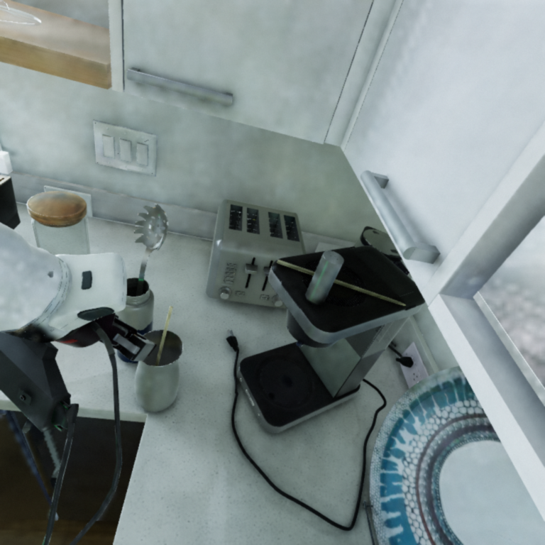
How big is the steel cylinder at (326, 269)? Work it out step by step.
Actual size ≈ 8.7 cm
Edges: (311, 302), (335, 252)
Size in pixels = sqrt((335 - 311)^2 + (302 - 252)^2) = 55 px
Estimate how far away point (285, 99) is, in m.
0.60
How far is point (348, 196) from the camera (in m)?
1.09
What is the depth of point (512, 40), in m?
0.28
